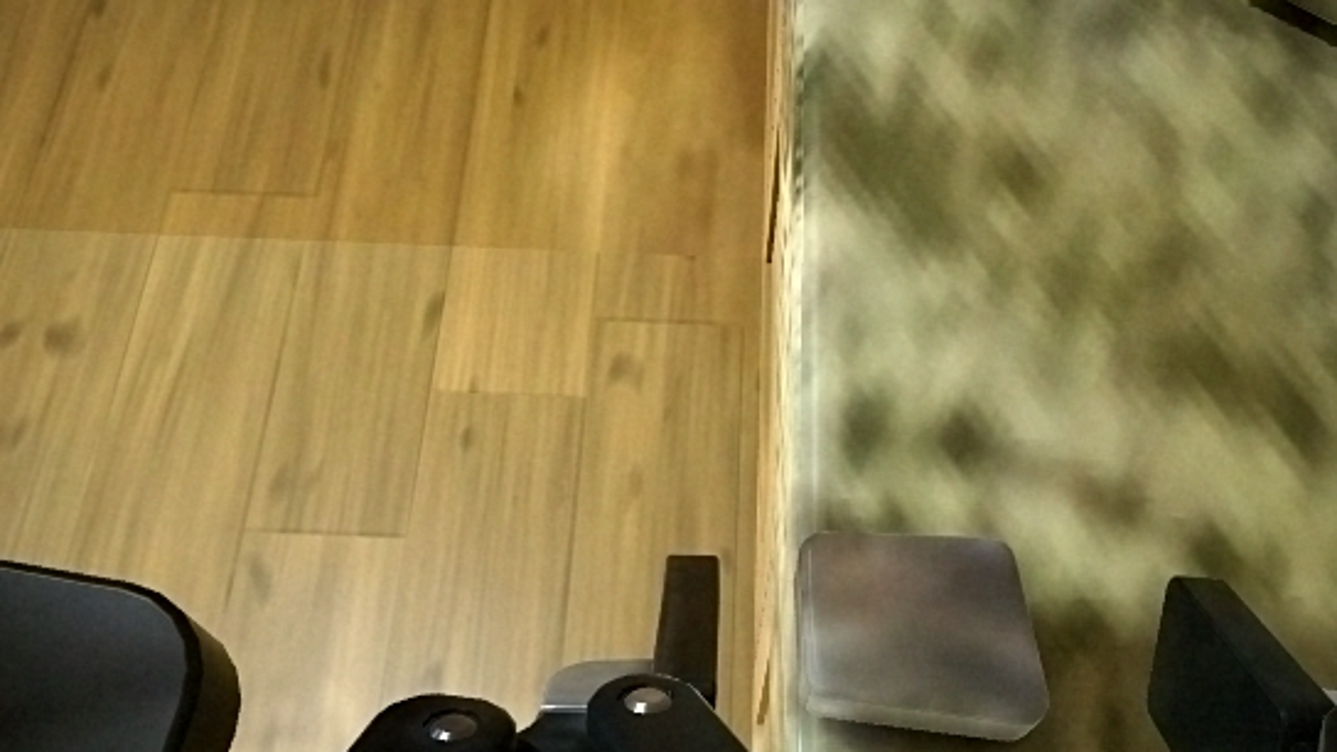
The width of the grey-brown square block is 36 millimeters.
